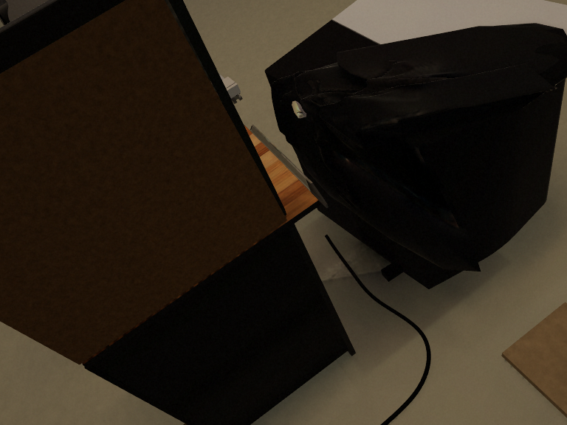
- Distance from camera to pixel (274, 212) minus distance to pixel (70, 221): what is it? Round it.
- It's 15cm deeper.
- What's the camera's distance to pixel (145, 292)? Round it.
- Depth: 58cm.
- Tell me how far into the scene pixel (125, 35) sits, measured from the camera. Round it.
- That's 39cm.
- what depth is pixel (176, 130) at
Round it.
- It's about 47cm away.
